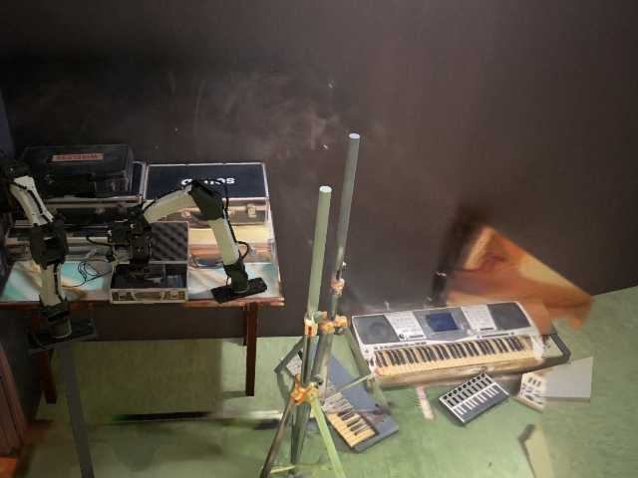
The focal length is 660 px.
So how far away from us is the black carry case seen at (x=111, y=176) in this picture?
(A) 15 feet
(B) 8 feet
(B) 8 feet
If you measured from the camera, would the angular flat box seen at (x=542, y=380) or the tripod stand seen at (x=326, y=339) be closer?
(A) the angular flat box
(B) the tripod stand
(B) the tripod stand
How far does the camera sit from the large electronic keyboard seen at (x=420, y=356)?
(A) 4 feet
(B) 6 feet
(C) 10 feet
(C) 10 feet
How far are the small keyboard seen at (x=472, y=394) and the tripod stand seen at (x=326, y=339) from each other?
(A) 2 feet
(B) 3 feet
(B) 3 feet
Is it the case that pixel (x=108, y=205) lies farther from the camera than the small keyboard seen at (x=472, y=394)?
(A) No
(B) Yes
(A) No
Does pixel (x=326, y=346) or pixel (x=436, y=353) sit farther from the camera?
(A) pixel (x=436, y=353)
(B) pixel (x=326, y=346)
(A) pixel (x=436, y=353)
